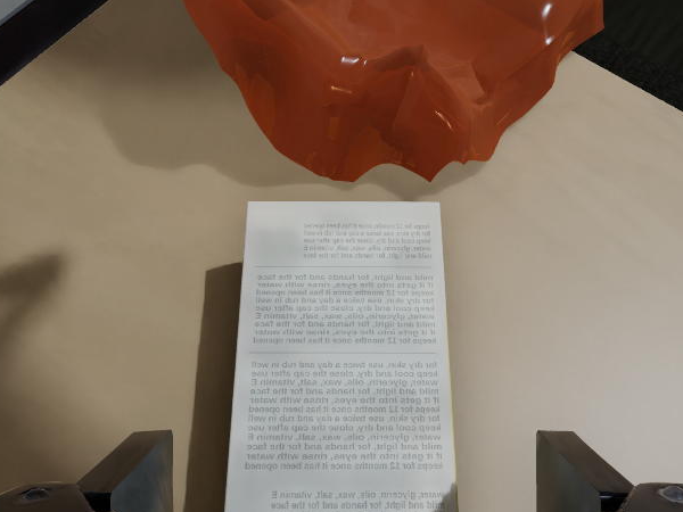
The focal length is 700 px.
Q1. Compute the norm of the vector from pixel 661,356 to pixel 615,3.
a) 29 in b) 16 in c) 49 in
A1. c

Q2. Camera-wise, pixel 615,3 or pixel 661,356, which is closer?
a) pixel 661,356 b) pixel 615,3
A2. a

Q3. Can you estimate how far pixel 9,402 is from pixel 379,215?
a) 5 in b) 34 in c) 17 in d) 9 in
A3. a

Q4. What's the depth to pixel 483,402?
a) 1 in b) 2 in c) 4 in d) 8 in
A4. d

